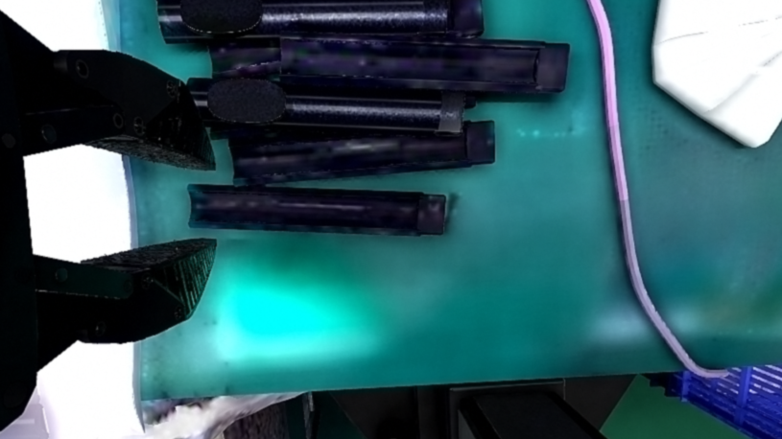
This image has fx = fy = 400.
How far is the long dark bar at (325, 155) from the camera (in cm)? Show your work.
True size ≈ 13.0 cm
Edge pixels: (233, 163), (494, 141)
Size in pixels = sqrt((494 - 233)^2 + (163 - 141)^2) = 262 px
Depth = focal length * true size / size in pixels = 400 * 13.0 / 262 = 19.8 cm
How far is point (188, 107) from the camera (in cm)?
15.1
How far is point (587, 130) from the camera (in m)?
0.200
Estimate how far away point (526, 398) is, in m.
0.576
